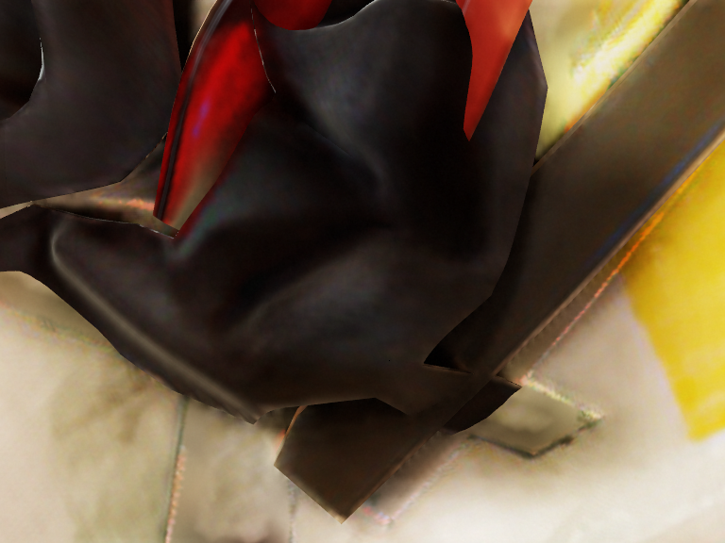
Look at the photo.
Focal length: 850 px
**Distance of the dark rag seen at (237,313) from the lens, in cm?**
15.7

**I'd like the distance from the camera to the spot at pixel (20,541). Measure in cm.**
17.8

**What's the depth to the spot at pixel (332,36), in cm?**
15.1

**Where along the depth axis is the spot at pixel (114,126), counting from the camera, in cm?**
16.0

